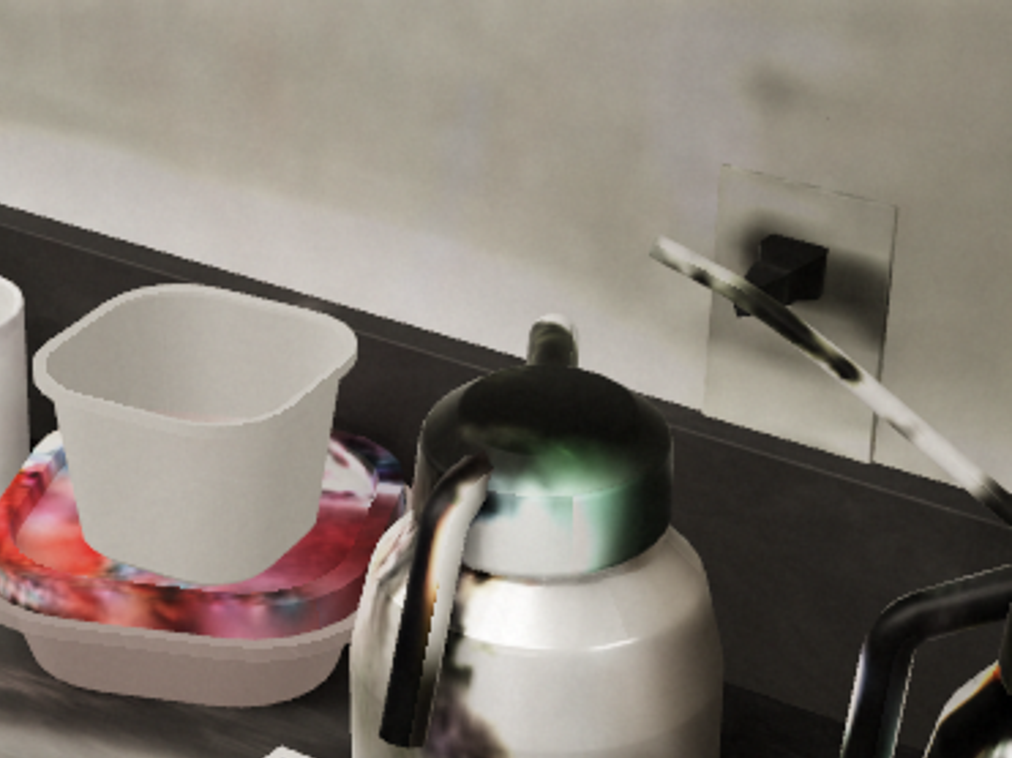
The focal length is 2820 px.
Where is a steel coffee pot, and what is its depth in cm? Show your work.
Location: (454, 653)
Edge pixels: (377, 549), (692, 549)
Size in pixels = 692 - 377 = 315 px
Real size ≈ 10.5 cm
Distance from the camera = focal length × real size / size in pixels = 2820 × 10.5 / 315 = 94.0 cm
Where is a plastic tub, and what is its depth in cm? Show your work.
Location: (214, 402)
Edge pixels: (49, 396), (324, 465)
Size in pixels = √((324 - 49)² + (465 - 396)²) = 284 px
Real size ≈ 11.0 cm
Distance from the camera = focal length × real size / size in pixels = 2820 × 11.0 / 284 = 109.2 cm
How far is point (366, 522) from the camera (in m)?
1.078
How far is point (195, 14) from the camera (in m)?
1.143
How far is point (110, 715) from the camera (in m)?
1.061
